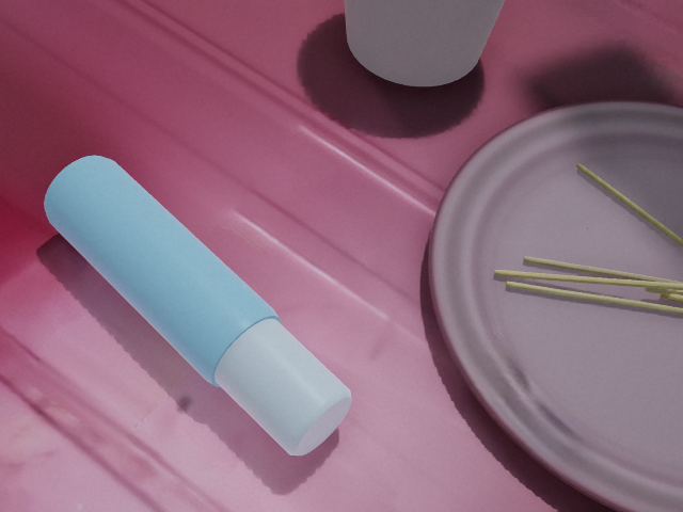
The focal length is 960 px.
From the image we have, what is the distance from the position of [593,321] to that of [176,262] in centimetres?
12.5

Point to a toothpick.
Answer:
[605, 186]

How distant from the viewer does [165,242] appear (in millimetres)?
261

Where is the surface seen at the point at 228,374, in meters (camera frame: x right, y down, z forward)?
(-0.029, 0.031, 0.248)

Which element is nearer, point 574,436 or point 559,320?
point 574,436

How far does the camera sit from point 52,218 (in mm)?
276

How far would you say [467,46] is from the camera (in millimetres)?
328

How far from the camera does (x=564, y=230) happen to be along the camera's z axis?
12.04 inches

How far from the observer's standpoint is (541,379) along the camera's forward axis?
273 mm

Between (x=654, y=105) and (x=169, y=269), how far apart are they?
18.3 centimetres

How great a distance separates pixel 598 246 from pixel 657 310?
0.028 meters

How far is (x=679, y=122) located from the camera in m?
0.331

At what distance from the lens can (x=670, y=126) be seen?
1.083 ft

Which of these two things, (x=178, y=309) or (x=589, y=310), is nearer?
(x=178, y=309)

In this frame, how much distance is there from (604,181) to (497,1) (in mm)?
69

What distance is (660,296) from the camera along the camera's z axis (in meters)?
0.293

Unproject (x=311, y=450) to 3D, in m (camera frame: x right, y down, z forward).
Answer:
(-0.008, 0.051, 0.253)

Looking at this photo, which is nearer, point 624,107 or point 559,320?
point 559,320
